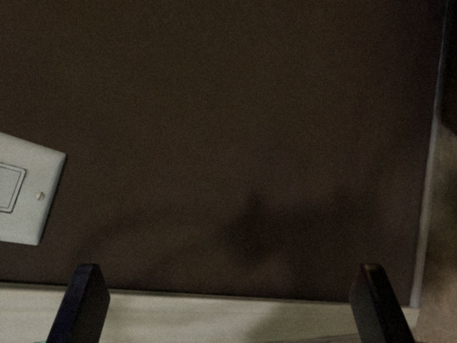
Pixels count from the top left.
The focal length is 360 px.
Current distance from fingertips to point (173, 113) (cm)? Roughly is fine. 26
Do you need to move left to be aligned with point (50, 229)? yes
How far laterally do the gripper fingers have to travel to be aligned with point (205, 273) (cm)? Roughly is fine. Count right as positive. -3
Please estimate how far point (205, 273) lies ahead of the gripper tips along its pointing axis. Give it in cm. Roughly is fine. 16
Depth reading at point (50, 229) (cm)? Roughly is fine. 29
